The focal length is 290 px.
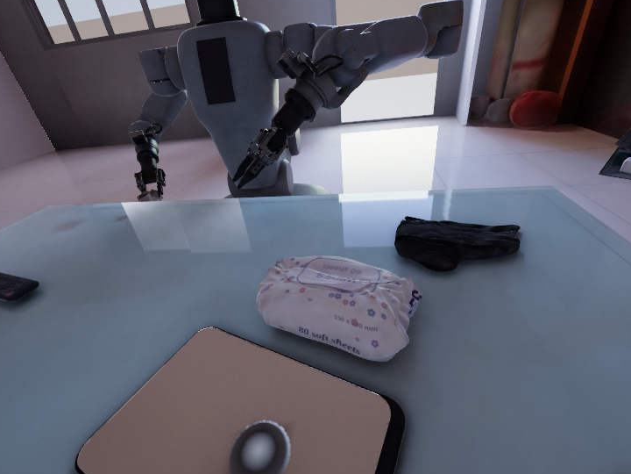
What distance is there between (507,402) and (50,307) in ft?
2.013

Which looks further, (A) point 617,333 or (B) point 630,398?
(A) point 617,333

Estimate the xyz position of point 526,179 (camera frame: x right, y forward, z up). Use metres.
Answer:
(1.213, 1.721, 0.329)

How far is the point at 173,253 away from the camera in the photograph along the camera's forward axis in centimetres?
55.1

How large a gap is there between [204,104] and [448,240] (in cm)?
71.0

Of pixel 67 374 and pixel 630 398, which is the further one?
pixel 67 374

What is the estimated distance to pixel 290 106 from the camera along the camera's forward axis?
534mm

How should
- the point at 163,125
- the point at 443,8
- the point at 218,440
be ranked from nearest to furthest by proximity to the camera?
the point at 218,440, the point at 443,8, the point at 163,125

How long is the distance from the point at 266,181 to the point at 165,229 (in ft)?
1.373

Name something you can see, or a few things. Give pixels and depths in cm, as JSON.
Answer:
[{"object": "wet wipes pack", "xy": [365, 327], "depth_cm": 28.5}, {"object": "dark grey cloth", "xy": [449, 251], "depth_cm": 43.4}]

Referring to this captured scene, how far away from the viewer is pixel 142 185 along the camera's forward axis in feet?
3.179

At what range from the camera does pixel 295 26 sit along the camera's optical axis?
0.739 m

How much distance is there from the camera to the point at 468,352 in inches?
12.42

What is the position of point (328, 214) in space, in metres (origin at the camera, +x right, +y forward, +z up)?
(0.027, 0.623, 0.047)

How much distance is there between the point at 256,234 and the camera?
579 millimetres

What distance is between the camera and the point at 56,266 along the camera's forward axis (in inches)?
21.72

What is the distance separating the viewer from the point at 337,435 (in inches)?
9.78

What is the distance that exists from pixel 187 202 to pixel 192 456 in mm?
630
